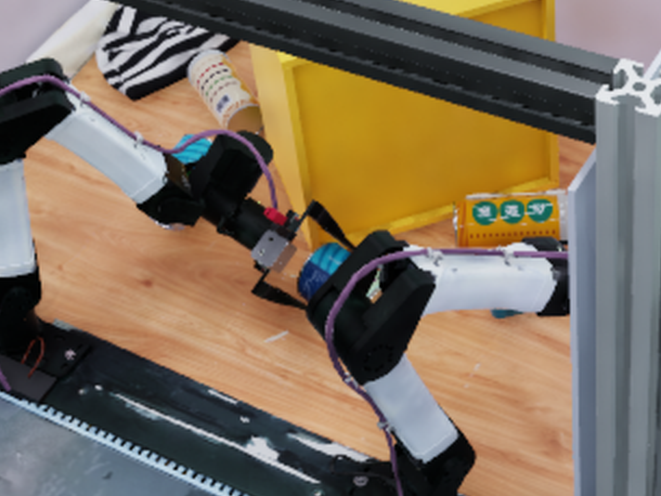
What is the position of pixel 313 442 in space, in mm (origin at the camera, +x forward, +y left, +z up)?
(2147, 22, -237)

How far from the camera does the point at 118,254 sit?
2.405 meters

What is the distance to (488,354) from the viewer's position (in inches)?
87.34

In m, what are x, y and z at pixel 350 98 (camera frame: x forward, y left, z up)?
(2.198, -0.024, 0.188)

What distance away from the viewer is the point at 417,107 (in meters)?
2.241

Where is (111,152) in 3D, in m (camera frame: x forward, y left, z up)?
(2.089, 0.263, 0.114)

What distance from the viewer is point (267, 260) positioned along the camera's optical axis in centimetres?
211.9

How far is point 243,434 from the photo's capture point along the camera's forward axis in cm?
216.7

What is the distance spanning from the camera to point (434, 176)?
2.337 metres

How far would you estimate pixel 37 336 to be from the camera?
7.502 feet

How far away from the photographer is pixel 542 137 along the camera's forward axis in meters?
2.345

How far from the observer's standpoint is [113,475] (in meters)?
2.143

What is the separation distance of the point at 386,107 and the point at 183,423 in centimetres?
47.4

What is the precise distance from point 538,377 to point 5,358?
68.7cm
